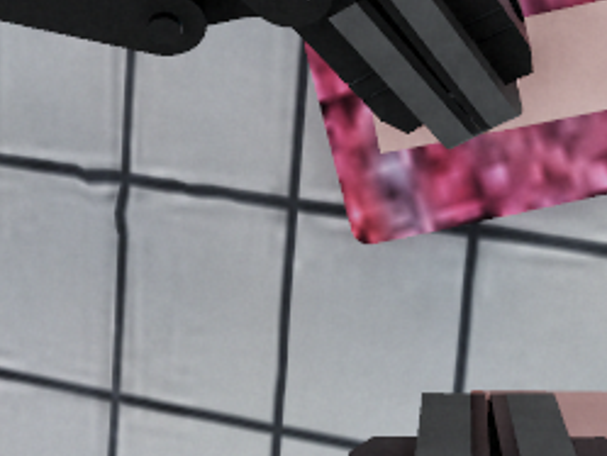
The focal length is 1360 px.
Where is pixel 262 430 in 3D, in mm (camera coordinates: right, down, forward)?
(-9, 42, 284)

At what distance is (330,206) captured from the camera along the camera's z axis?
0.272 metres

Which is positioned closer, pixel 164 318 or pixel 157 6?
pixel 157 6

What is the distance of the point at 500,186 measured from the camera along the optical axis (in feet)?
0.838

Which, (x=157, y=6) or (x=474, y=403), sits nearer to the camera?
(x=474, y=403)

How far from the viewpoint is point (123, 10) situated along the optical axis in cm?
19.8

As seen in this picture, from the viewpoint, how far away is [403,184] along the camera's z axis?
10.35 inches

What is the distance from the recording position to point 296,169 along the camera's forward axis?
0.274m

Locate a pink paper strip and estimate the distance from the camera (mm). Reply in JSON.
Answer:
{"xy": [581, 37], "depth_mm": 243}

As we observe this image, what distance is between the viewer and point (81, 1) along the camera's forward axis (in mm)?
196

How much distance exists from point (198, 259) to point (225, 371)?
0.024 metres

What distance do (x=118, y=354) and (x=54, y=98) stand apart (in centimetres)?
5.6

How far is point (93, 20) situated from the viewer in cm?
19.9

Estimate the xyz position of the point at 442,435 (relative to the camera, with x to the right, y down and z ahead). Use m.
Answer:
(0.013, 0.019, 0.125)

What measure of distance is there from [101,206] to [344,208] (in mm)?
55

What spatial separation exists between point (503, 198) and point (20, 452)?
4.97 inches

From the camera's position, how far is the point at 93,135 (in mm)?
291

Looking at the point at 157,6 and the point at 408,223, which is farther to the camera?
the point at 408,223
